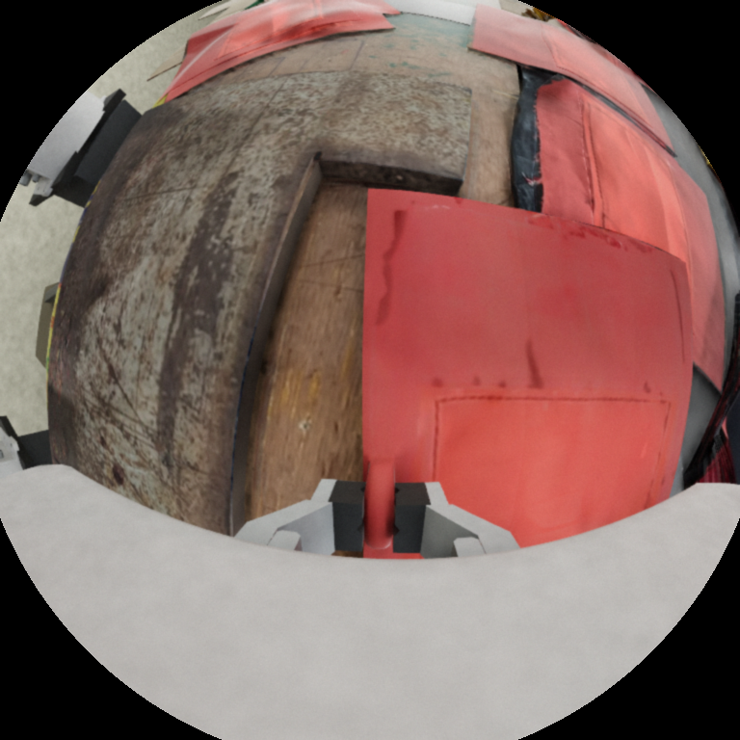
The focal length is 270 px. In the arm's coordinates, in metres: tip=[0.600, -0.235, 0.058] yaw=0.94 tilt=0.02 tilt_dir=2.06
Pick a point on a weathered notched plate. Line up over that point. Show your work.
Weathered notched plate: pixel (165, 264)
Going straight down, the gripper lands at: (381, 457)
Offset right in the image ≈ -0.115 m
Offset up in the image ≈ 0.096 m
Image right, in the arm's axes = (cos(yaw), sin(yaw)) = (cos(0.94), sin(0.94)) = (0.590, 0.808)
Image up, in the arm's axes = (-sin(yaw), cos(yaw)) = (-0.808, 0.590)
Move = offset right × image right + offset up × image up = -0.115 × (0.590, 0.808) + 0.096 × (-0.808, 0.590) = (-0.145, -0.036) m
Target = tip + move = (0.600, -0.235) + (-0.145, -0.036) = (0.455, -0.271) m
Distance to move = √((-0.145)² + (-0.036)²) = 0.149 m
Already lined up (within 0.02 m)? 0.149 ≥ 0.02, so no
